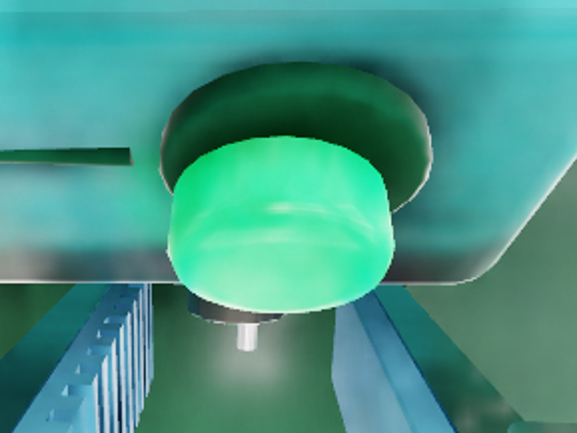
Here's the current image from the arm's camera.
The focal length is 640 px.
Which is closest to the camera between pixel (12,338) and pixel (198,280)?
Pixel (198,280).
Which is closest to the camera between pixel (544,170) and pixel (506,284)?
Pixel (544,170).
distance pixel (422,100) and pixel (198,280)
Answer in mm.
18 mm.
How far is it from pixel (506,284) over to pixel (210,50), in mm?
83 mm.
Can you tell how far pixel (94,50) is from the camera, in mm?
35 mm.
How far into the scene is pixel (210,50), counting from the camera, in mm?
36 mm.
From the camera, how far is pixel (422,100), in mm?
40 mm.
